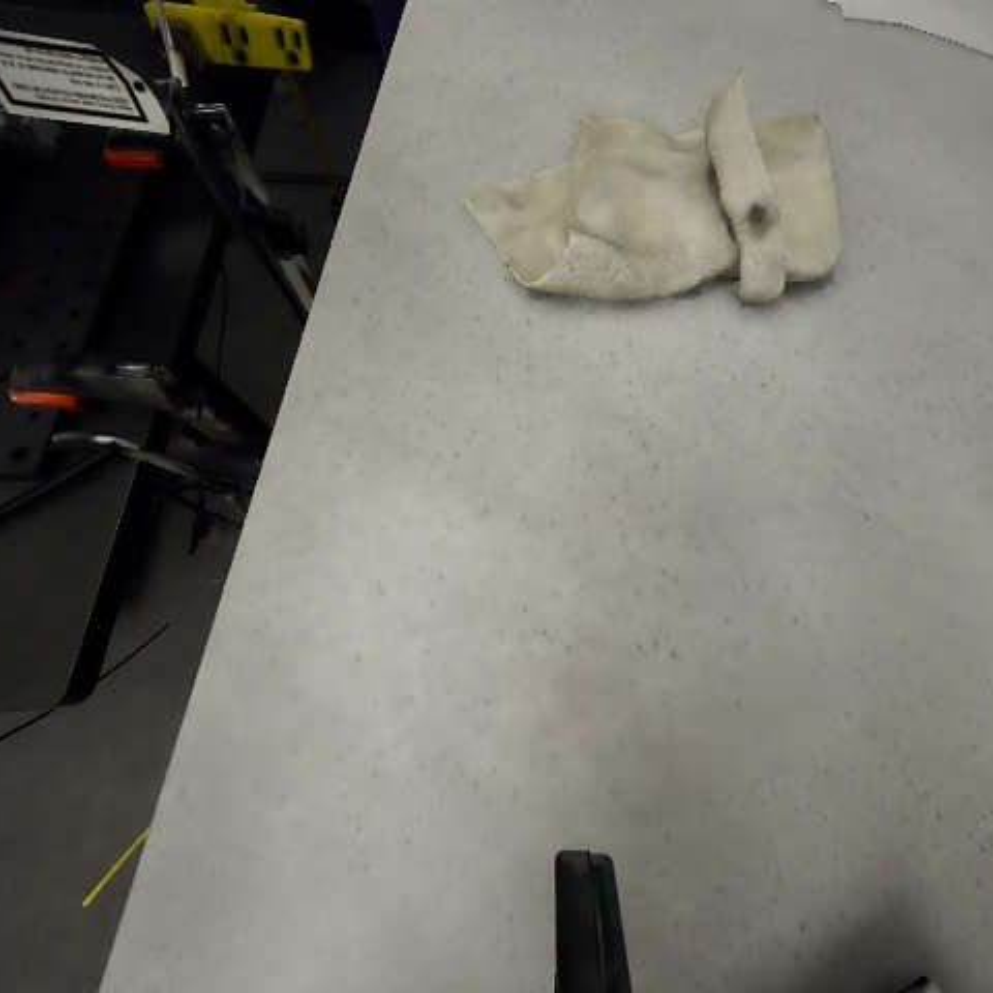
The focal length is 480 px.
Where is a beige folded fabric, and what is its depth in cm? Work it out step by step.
Pixel: (667, 230)
Edges: (498, 254), (833, 166)
Span in the image = √((833 - 498)² + (254 - 166)²) = 346 px
Physical span ≈ 21.8 cm
Depth = focal length · physical span / span in the image = 480 · 21.8 / 346 = 30.2 cm
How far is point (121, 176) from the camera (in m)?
0.35
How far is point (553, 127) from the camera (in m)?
0.35
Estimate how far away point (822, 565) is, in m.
0.25
